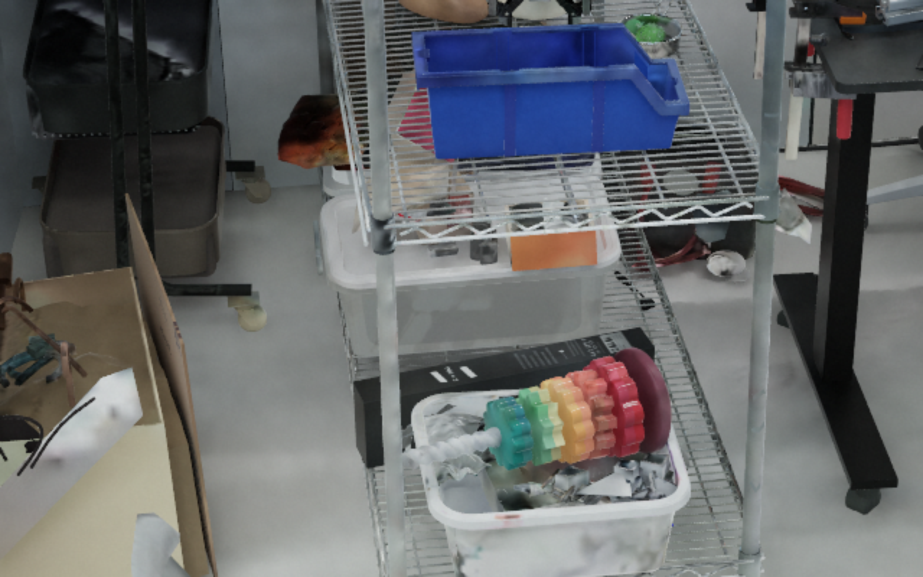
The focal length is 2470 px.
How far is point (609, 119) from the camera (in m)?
3.270
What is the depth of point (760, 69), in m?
3.860
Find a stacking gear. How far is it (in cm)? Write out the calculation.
Location: (519, 426)
Opposite edges: (501, 398), (517, 468)
Apparent span = √((517 − 501)² + (468 − 398)²) = 72 px
Physical span ≈ 10.1 cm
Distance from the camera = focal length × physical span / apparent span = 2470 × 10.1 / 72 = 346.5 cm
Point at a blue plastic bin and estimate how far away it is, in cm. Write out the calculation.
Location: (545, 85)
Opposite edges: (428, 95), (683, 84)
Apparent span = √((683 − 428)² + (95 − 84)²) = 255 px
Physical span ≈ 35.0 cm
Distance from the camera = focal length × physical span / apparent span = 2470 × 35.0 / 255 = 339.0 cm
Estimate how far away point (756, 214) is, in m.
3.210
